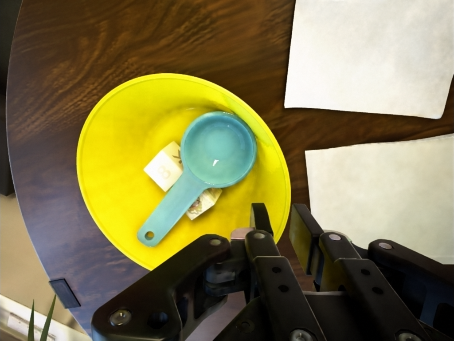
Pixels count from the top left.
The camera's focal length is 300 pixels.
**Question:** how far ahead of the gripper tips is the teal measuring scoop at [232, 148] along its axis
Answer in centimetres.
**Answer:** 11.3 centimetres ahead.

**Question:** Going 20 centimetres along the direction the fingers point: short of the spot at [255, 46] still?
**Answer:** no

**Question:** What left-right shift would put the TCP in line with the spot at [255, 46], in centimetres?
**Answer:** About 0.3 centimetres left.

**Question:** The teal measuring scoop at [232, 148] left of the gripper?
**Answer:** yes

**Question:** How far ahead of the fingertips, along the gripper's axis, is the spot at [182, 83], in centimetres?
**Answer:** About 6.6 centimetres, forward only.

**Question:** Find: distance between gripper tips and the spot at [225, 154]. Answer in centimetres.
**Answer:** approx 11.7 centimetres

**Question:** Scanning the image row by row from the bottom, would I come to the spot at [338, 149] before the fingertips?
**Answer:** No.

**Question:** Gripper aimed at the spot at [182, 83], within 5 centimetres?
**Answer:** no

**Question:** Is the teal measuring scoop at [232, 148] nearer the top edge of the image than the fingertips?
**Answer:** Yes.

